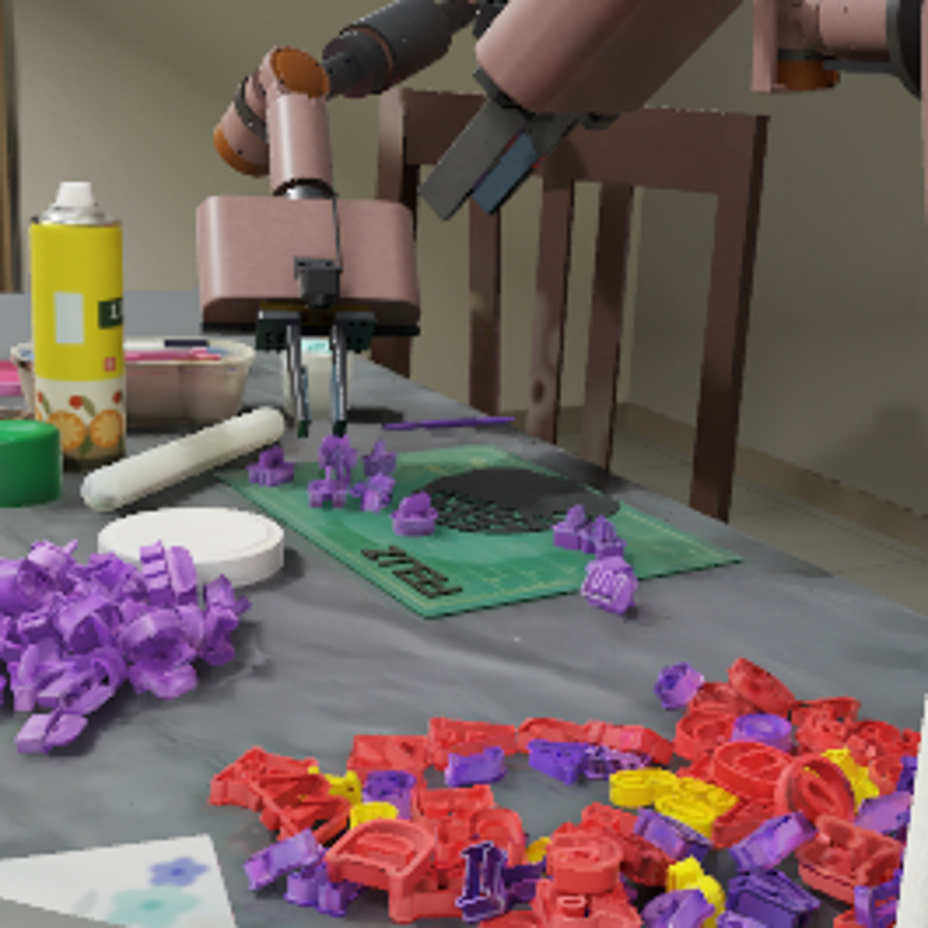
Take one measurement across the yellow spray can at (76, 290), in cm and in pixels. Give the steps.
Physical span ≈ 19.2 cm
Opposite edges: (74, 182), (82, 472)
Span in pixels = √((82 − 74)² + (472 − 182)²) = 290 px
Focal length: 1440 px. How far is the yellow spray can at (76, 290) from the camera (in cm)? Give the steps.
Distance from the camera = focal length × physical span / span in pixels = 1440 × 19.2 / 290 = 95.3 cm
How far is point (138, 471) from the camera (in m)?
0.91
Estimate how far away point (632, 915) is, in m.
0.47
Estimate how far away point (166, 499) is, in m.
0.93
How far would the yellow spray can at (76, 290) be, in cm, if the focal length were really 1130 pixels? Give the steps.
Distance from the camera = focal length × physical span / span in pixels = 1130 × 19.2 / 290 = 74.8 cm
